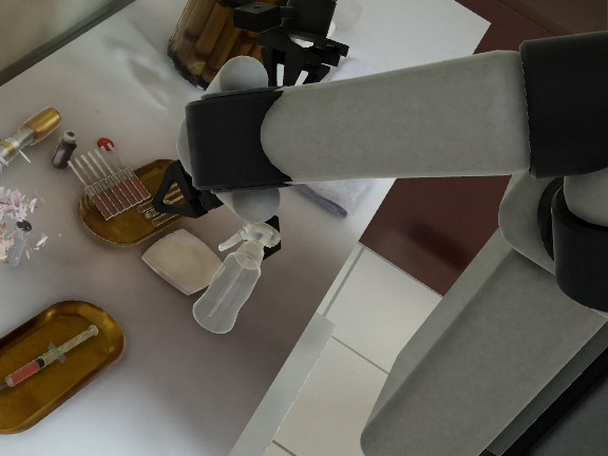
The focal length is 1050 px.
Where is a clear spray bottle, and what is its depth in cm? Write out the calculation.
Pixel: (217, 301)
Endpoints: (214, 275), (249, 294)
Span in pixels = √((249 − 214)² + (294 − 275)²) = 40 px
Physical span ≈ 4.3 cm
Depth = focal length × physical span ÷ span in pixels = 1050 × 4.3 ÷ 40 = 112.9 cm
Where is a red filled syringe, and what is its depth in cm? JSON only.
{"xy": [39, 361], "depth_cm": 100.0}
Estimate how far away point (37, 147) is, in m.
1.251
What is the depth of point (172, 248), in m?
1.199
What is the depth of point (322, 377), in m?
2.458
